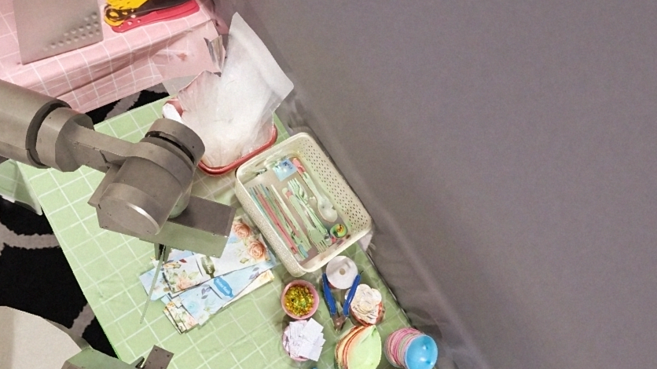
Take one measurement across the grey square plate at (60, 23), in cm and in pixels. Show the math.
Actual size ≈ 17.4 cm
Edge pixels: (16, 30), (98, 6)
Size in the image = √((98 − 16)² + (30 − 6)²) = 85 px
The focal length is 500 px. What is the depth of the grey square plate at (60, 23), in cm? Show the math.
Distance from the camera = focal length × actual size / size in the image = 500 × 17.4 / 85 = 102.4 cm
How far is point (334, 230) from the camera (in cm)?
107.8
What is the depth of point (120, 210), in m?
0.45
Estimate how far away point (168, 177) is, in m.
0.46
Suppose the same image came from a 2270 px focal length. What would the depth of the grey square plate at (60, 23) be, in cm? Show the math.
Distance from the camera = focal length × actual size / size in the image = 2270 × 17.4 / 85 = 464.7 cm
